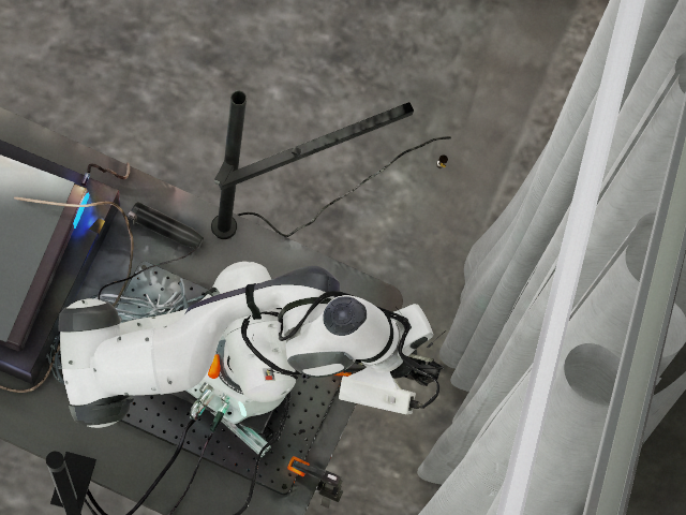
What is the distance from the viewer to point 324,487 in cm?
461.0

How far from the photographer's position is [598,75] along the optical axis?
3.74 meters

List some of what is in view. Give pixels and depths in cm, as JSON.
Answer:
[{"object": "dark gray cylinder", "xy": [147, 218], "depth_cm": 467.1}]

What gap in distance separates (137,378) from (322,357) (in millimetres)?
306

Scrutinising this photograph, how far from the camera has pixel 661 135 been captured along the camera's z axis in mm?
3188

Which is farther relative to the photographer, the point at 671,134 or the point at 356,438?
the point at 356,438

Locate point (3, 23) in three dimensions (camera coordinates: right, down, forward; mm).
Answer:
(-808, -558, 5693)

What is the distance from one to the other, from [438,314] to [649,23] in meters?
2.18

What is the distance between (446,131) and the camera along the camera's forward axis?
5648mm

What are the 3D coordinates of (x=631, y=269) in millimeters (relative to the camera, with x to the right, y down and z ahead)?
(392, 17, 3238)

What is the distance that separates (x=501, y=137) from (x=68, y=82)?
3.387ft

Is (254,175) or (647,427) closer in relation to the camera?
(647,427)

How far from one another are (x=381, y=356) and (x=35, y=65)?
1.99 meters

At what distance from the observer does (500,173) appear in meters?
5.62

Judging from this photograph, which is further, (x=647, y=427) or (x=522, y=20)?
(x=522, y=20)

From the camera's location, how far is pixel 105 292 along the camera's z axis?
4661 mm

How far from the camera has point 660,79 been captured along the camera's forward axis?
3.32m

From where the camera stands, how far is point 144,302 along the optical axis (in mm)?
4642
